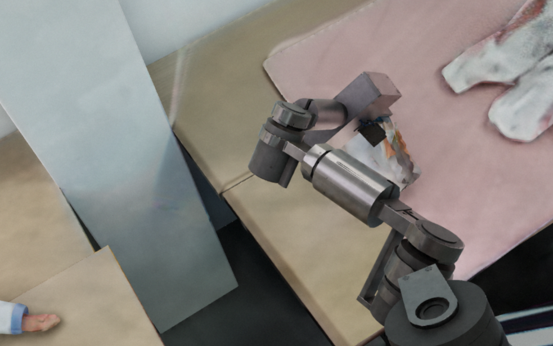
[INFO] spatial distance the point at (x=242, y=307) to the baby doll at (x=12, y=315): 0.92 meters
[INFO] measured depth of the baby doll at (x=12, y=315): 1.21 meters
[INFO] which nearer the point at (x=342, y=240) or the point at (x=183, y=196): The point at (x=342, y=240)
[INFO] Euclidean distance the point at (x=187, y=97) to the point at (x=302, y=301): 0.55 meters
